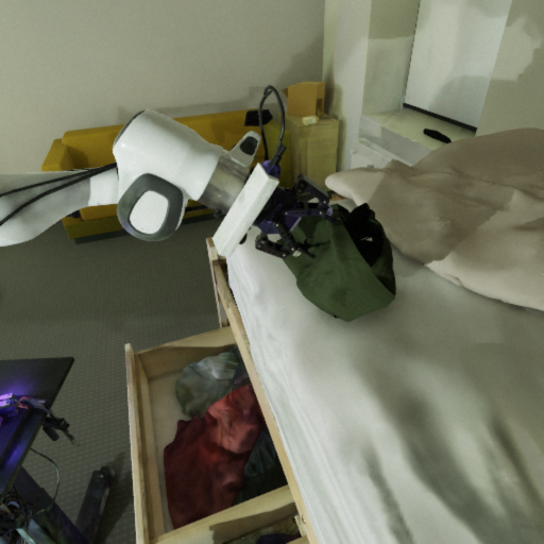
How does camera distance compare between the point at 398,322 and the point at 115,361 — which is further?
the point at 115,361

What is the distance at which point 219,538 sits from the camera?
0.919 metres

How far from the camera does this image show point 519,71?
186.4 cm

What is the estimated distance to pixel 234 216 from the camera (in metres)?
0.514

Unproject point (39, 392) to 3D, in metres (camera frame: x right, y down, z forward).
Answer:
(-0.678, 0.352, 1.105)

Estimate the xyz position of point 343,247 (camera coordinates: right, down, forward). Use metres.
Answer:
(0.110, -0.038, 0.580)

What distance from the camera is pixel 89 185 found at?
630mm

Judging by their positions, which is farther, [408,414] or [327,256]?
[327,256]

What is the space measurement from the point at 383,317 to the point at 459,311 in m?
0.139

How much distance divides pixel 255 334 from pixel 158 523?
561 millimetres

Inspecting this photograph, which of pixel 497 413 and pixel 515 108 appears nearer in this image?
pixel 497 413

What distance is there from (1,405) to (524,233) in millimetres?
1314

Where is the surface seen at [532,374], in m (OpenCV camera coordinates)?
(0.394, 0.155, 0.572)

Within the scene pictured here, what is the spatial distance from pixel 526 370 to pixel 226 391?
2.880 feet

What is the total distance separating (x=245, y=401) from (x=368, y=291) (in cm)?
69.9

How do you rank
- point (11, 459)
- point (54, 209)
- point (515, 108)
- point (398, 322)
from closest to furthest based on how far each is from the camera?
point (54, 209) < point (398, 322) < point (11, 459) < point (515, 108)

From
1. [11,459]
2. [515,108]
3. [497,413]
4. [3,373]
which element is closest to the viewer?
[497,413]

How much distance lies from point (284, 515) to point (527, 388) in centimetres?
71.5

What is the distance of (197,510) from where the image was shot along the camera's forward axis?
0.978 meters

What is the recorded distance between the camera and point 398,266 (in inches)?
31.50

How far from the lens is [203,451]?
3.384ft

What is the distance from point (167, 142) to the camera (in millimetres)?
501

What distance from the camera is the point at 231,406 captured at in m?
1.101
